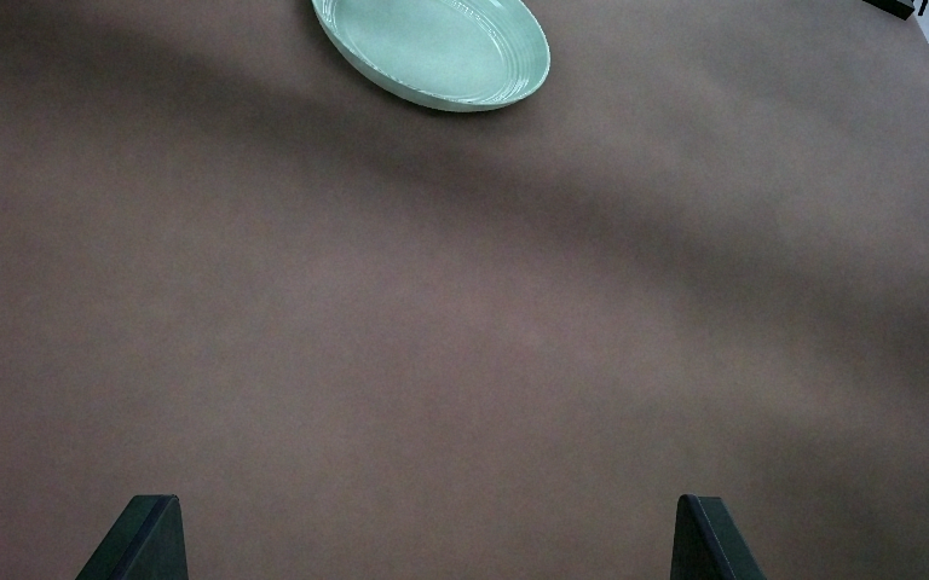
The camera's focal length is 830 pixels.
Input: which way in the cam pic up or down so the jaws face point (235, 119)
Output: It has to go up to point at point (235, 119).
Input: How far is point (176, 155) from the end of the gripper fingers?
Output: My estimate: 0.407 m.
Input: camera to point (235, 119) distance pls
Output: Approximately 0.537 m.
